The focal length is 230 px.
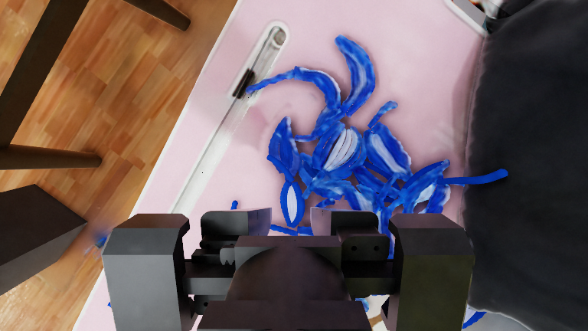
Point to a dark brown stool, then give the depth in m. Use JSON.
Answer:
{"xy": [54, 30], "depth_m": 0.307}

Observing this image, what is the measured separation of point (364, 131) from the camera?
225mm

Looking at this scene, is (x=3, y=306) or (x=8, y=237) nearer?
(x=8, y=237)

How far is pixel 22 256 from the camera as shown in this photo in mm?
418

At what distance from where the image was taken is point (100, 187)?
533 mm

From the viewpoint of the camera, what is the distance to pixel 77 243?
1.839 feet

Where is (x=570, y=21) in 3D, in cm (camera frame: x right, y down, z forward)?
(18.6, -9.6, 15.5)

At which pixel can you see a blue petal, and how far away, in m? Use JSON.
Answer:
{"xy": [291, 192], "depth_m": 0.226}

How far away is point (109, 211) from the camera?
0.545 meters

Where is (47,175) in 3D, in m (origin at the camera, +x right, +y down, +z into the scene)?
(-0.560, 0.022, 0.526)

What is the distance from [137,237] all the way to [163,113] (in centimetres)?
46.2

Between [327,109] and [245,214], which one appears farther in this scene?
[327,109]

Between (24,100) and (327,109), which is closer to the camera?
(327,109)

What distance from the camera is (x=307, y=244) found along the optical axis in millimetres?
105

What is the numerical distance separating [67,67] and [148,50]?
0.577 feet

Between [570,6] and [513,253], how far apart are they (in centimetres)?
19.1

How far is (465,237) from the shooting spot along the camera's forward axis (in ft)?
0.372

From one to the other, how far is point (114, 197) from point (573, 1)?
2.449 feet

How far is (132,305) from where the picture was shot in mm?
115
